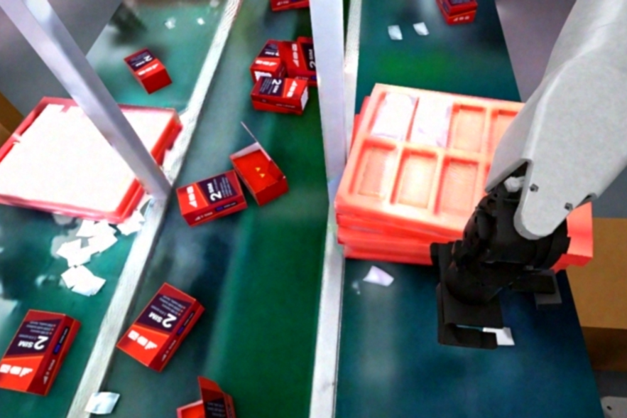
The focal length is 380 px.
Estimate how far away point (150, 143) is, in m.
0.954
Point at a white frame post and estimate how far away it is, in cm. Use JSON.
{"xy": [330, 28], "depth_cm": 53.5}
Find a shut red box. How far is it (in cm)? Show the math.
Position in the image: (168, 313)
Edges: (141, 312), (182, 341)
Apparent span = √((182 - 141)² + (341 - 312)²) = 50 px
Actual span ≈ 9.5 cm
Distance from the camera = focal length × actual span / apparent span = 380 × 9.5 / 50 = 72.2 cm
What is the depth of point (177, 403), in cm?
70.0
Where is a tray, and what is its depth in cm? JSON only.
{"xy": [24, 195], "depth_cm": 90.0}
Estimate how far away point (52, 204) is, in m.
0.900
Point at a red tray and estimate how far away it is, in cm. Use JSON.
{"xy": [414, 187], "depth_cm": 70.4}
